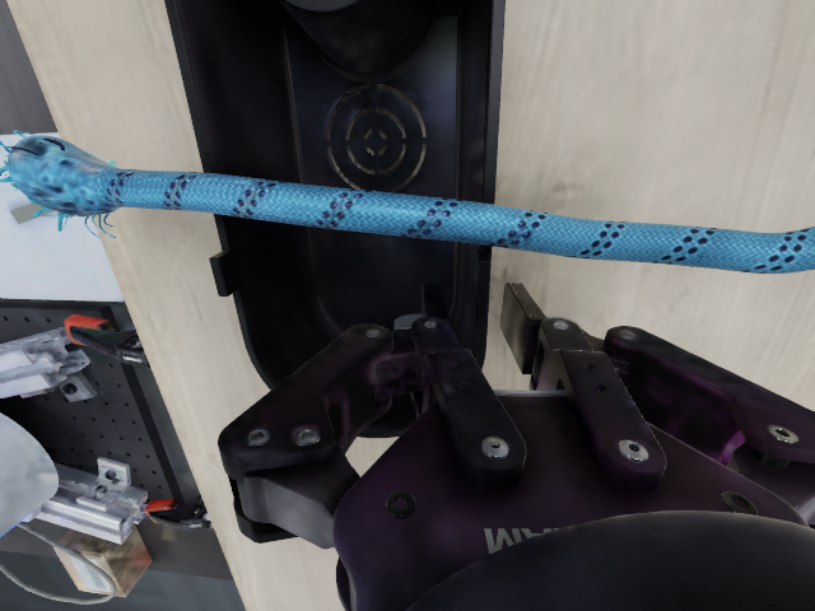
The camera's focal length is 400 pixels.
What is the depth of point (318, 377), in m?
0.100
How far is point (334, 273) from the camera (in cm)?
20.3
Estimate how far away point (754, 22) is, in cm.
14.5
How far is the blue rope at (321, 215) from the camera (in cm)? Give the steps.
Actual size ≈ 25.0 cm
Endpoints: (6, 177), (790, 272)
Apparent size = √((790 - 6)² + (272 - 177)²) = 790 px
Depth = focal length · actual size / apparent size = 400 · 25.0 / 790 = 12.7 cm
